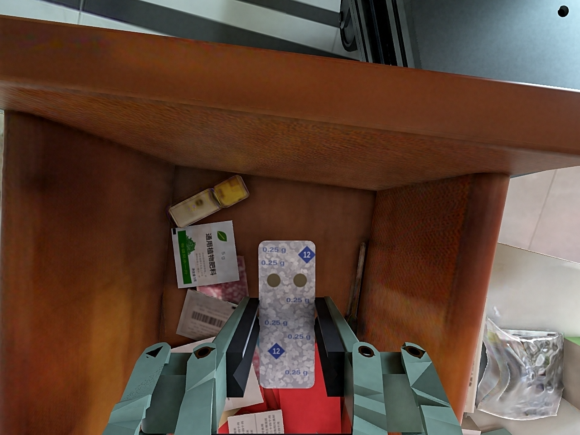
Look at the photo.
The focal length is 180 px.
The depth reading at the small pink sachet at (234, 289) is 189 millimetres.
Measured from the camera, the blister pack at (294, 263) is 125 millimetres away.
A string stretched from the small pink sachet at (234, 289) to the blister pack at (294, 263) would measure 98 millimetres.
